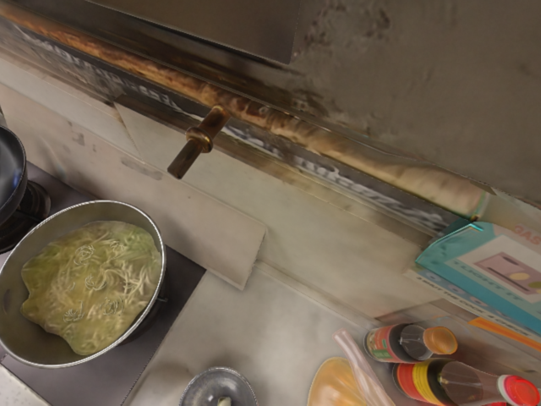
depth from camera for the spot at 234,56
In inches, please. A rough figure will do. Reply in plain English.
11 in from the camera.
how far away is the grey metal pan at 44,252 from the camera in this shot
In inches, please. A rough figure will do. Reply in plain English.
It's roughly 21 in from the lens.
Identify the one closer to the camera: the spot at 516,289 or the dark bottle at 398,337. Reply in plain English.
The spot at 516,289 sits closer.
Which one is closer up, the spot at 428,258 or the beige splash board at 115,172? Reply in plain English.
The spot at 428,258, I think.
Where along the depth axis is the spot at 436,110, counting from the camera (inches)? A rough figure will do. Reply in plain English.
Looks like 9 in.
Which is farther away in this picture, the spot at 79,369 or the spot at 532,297? Reply in plain English.
That would be the spot at 79,369.
Please report the distance between the lens and the spot at 398,97. In inches, please. A rough figure will do. Reply in plain English.
9 in or so.
I need the actual distance from the grey metal pan at 44,252 to the dark bottle at 398,337, not the on-screen one. In inches, please. A rough figure will do. Reply in plain English.
My estimate is 28 in.
